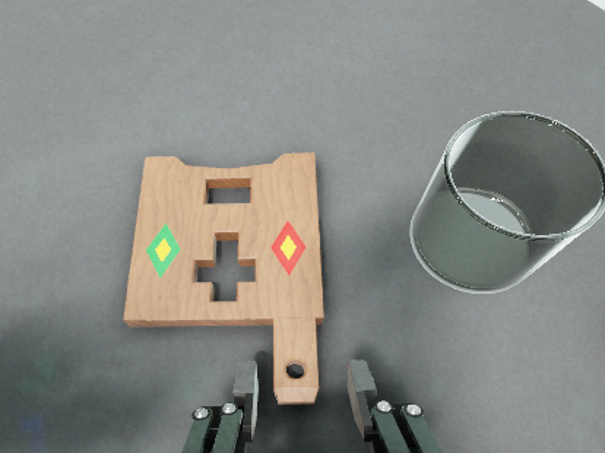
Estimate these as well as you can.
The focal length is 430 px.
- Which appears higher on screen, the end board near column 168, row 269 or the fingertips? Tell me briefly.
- The end board near column 168, row 269 is higher in the image.
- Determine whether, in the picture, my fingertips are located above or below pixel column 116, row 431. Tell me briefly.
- The fingertips appear above pixel column 116, row 431 in the picture.
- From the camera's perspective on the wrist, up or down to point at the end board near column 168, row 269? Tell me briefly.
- Up, as the camera sees it.
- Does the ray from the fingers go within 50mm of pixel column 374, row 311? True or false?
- true
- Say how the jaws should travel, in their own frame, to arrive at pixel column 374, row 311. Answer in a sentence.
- It's 37mm to the right, 11mm up and 39mm forward in the gripper's frame.
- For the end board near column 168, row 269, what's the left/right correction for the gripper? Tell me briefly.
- Roughly 66mm to the left.
